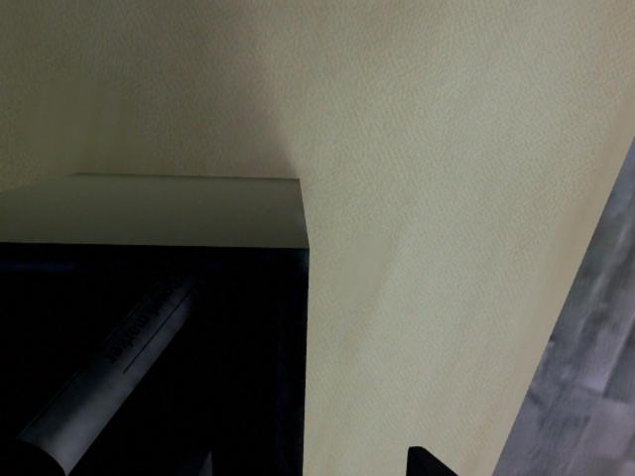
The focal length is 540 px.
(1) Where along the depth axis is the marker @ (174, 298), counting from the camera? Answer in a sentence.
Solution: The marker @ (174, 298) lies at roughly 18.1 cm from the camera.
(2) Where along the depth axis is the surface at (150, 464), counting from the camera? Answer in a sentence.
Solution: The surface at (150, 464) lies at roughly 16.6 cm from the camera.
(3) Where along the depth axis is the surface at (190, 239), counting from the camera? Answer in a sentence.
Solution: The surface at (190, 239) lies at roughly 10.9 cm from the camera.
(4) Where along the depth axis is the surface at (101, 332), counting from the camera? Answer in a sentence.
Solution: The surface at (101, 332) lies at roughly 22.9 cm from the camera.
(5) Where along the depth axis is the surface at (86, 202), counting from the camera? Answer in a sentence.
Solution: The surface at (86, 202) lies at roughly 14.8 cm from the camera.
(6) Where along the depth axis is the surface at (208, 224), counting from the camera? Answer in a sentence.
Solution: The surface at (208, 224) lies at roughly 12.4 cm from the camera.
